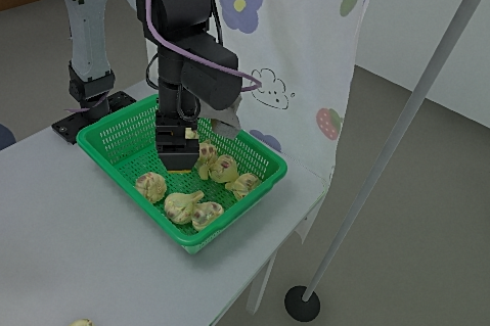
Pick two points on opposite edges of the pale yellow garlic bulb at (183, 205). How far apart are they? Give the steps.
Real span ~ 5.8 cm
Endpoints: (182, 193), (185, 223)
Span in the image = sqrt((185 - 182)**2 + (223 - 193)**2) = 30 px
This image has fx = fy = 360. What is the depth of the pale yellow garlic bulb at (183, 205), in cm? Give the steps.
Depth = focal length * real span / span in the image = 360 * 5.8 / 30 = 69.6 cm
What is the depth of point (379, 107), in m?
2.325
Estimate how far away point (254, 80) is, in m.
0.460
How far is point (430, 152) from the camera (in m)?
2.083
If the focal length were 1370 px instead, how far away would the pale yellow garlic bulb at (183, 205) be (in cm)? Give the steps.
Depth = focal length * real span / span in the image = 1370 * 5.8 / 30 = 264.9 cm
